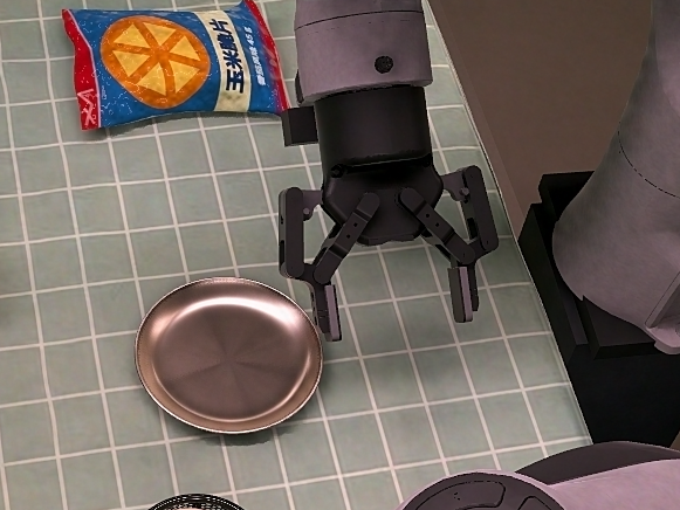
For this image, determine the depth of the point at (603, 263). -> The camera is 1.172 m from the point at (603, 263).
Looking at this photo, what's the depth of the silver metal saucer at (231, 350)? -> Close to 1.144 m.
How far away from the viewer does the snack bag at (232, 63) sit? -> The depth is 1.261 m.
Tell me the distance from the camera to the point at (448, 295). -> Close to 1.202 m.
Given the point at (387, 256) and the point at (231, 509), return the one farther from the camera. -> The point at (387, 256) sits farther back.
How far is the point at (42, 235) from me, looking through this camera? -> About 1.187 m.
